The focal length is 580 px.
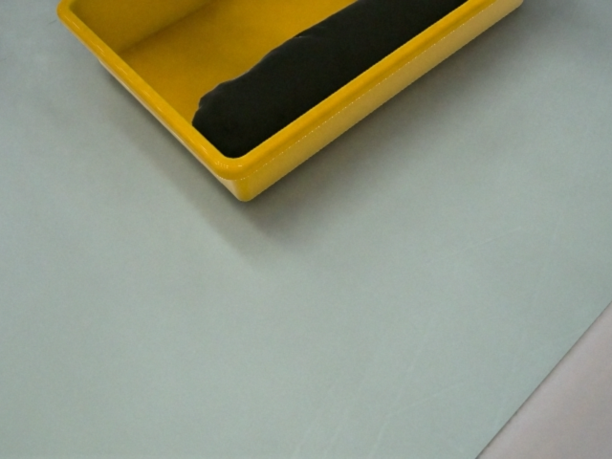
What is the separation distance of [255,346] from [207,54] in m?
0.289

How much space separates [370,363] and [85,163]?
0.282m

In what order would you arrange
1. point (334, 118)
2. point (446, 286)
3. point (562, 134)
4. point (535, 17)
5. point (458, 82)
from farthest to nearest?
1. point (535, 17)
2. point (458, 82)
3. point (562, 134)
4. point (334, 118)
5. point (446, 286)

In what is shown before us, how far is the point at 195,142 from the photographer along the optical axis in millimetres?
399

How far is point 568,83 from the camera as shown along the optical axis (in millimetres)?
511

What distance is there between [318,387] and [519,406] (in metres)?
0.125

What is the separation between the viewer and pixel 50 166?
1.559ft

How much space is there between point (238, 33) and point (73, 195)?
0.725 feet

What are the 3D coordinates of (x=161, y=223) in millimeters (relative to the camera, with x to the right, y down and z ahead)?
(-111, -5, 444)

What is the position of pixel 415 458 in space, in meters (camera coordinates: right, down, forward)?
(0.065, 0.137, 0.352)

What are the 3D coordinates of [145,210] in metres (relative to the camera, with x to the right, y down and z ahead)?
(-0.125, -0.015, 0.450)

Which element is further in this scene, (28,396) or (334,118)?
(334,118)

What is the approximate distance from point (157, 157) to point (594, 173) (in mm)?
347

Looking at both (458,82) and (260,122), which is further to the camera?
(458,82)

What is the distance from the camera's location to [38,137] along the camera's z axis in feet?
1.617

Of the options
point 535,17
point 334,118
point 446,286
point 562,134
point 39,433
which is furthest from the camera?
point 535,17

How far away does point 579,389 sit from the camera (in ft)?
0.602

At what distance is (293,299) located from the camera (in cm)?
40.8

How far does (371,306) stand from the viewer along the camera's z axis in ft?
1.326

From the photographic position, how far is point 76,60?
21.34 inches

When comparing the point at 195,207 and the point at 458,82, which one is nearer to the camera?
the point at 195,207

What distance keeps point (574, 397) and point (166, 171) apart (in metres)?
0.362

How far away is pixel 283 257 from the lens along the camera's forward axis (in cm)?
42.6
